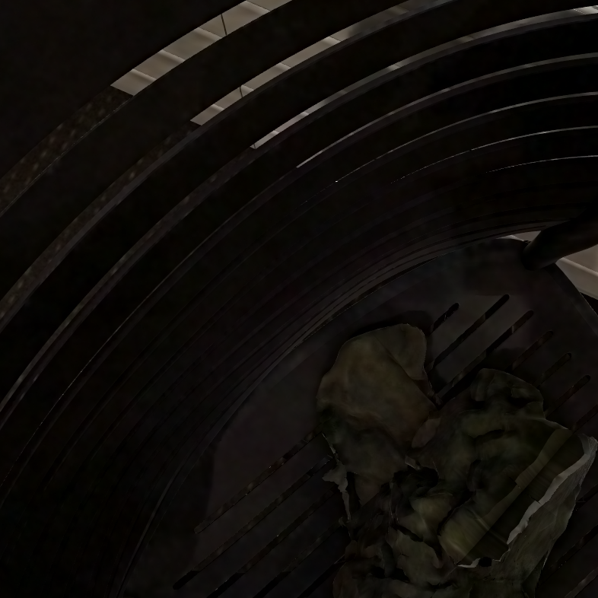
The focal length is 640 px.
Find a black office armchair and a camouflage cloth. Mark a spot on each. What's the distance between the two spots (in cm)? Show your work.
Black office armchair: pixel (122, 532), depth ≈ 39.6 cm
Camouflage cloth: pixel (438, 535), depth ≈ 45.3 cm
Gap across the image ≈ 20.0 cm
Depth gap = 45.3 − 39.6 = 5.7 cm
Total distance = √(gap across the image² + depth gap²) = √(20.0² + 5.7²) = 20.8 cm
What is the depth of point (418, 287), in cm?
57.5
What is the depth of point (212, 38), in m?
0.718
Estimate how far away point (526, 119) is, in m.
0.341
